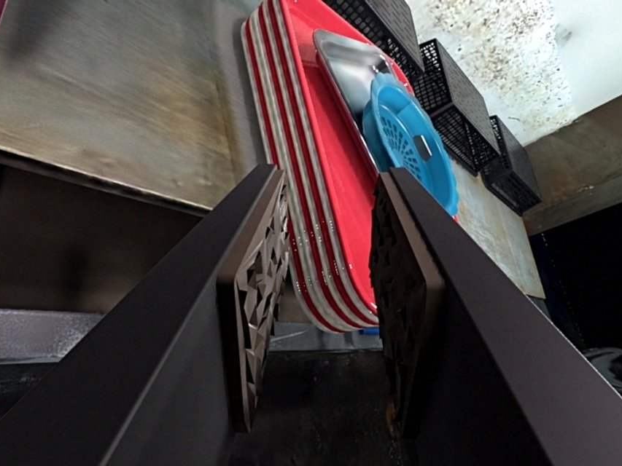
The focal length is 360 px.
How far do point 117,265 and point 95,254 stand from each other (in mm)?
29

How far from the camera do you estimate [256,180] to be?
67mm

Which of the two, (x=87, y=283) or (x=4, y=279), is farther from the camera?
(x=87, y=283)

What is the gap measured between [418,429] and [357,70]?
0.569m

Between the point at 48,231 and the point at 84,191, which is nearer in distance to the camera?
the point at 48,231

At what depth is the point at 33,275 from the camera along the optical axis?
1.352 feet

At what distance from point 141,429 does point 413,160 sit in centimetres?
60.1

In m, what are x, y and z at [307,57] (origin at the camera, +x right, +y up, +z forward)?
(-0.004, 0.223, 0.458)

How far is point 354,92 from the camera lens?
1.659ft

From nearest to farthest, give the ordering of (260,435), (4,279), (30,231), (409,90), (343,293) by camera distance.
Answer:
(343,293) < (4,279) < (30,231) < (409,90) < (260,435)

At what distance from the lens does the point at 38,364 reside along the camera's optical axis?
854 mm

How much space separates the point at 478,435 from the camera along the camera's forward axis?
1.12 inches

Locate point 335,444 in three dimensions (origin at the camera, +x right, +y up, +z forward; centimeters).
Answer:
(9.7, -81.9, 140.1)

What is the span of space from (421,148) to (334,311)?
0.359m

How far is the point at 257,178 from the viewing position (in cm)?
6.9

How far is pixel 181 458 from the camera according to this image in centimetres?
3.1

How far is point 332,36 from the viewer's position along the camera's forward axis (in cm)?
46.0
